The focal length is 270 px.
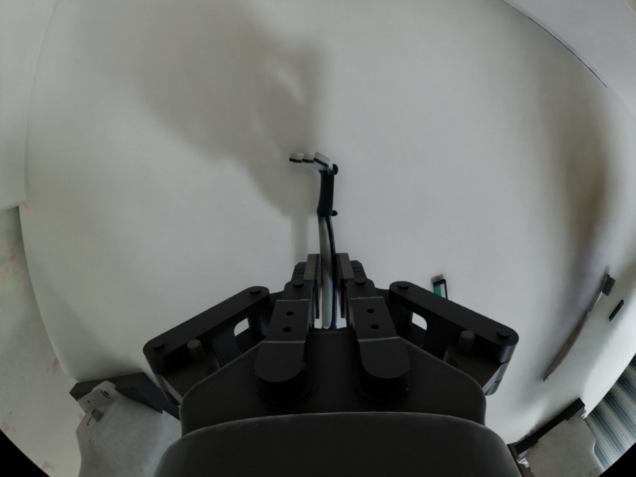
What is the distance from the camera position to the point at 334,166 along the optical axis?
0.143 m

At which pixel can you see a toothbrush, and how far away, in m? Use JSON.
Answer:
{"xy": [606, 289], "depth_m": 0.202}

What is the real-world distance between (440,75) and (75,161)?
0.998 feet

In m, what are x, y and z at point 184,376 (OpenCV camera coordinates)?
(-0.043, 0.044, 0.073)

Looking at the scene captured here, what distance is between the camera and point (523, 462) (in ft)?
1.104

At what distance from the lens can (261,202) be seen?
185 mm

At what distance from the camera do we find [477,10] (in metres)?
0.132

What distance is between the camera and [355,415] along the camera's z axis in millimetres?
30

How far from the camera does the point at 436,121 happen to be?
16.5 cm

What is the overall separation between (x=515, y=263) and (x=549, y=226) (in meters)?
0.050

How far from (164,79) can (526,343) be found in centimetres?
43.2

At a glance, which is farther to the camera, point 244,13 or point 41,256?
point 41,256

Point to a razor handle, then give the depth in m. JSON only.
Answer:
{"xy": [328, 282], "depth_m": 0.158}

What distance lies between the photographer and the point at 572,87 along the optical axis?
145 mm

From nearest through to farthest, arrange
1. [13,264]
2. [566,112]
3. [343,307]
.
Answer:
[343,307] → [566,112] → [13,264]

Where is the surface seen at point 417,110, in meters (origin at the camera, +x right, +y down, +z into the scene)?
(0.067, -0.087, 0.163)

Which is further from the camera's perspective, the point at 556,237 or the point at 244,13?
the point at 556,237

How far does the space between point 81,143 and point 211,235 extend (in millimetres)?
152

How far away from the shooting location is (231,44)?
14.7 centimetres
